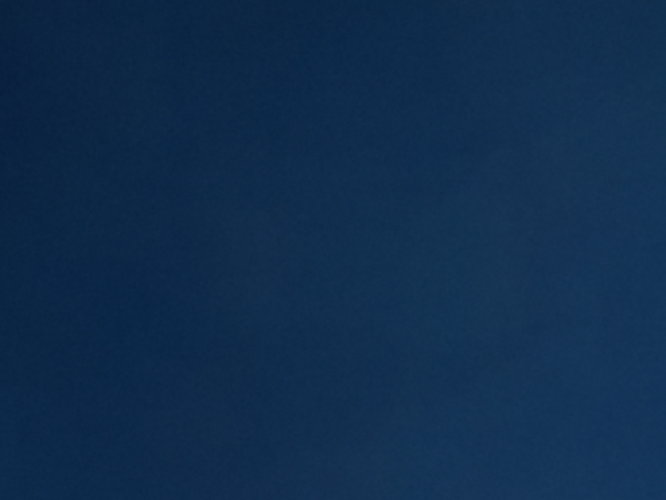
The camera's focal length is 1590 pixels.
Input: Tell me the distance from the camera to the point at (327, 63). No need to be exact. Don't use digits.
Output: Nineteen centimetres
Input: Based on this photo, what's the distance between the point at (454, 479) and the point at (210, 335)? No need to be exact. Don't use digits.
Output: Four centimetres
Input: Measure the straight-line distance from the point at (604, 438) to the point at (7, 184). No need to be exact. Don't use digits.
Output: Eight centimetres
Input: From where this photo was taken, how far away is the point at (454, 479)? No need to be exact. Don't use digits.
Output: Twenty centimetres
